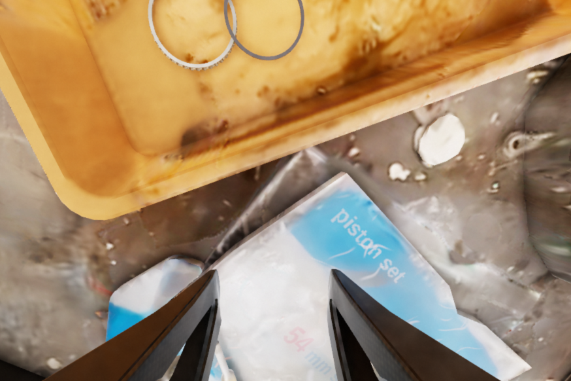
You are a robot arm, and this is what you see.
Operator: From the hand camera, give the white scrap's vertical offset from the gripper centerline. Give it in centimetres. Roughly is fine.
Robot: Go 5 cm up.
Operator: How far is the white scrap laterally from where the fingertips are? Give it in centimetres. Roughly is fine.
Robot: Roughly 14 cm to the right.
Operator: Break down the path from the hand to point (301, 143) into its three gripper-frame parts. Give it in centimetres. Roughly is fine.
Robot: Move the gripper 2 cm to the right, 5 cm up and 5 cm forward.
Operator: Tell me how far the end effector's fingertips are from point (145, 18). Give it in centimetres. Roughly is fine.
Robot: 18 cm, roughly.
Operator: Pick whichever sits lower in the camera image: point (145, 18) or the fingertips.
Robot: In the camera image, the fingertips appear lower than point (145, 18).
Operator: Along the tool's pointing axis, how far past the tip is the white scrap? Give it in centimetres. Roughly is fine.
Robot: The white scrap is 10 cm ahead.
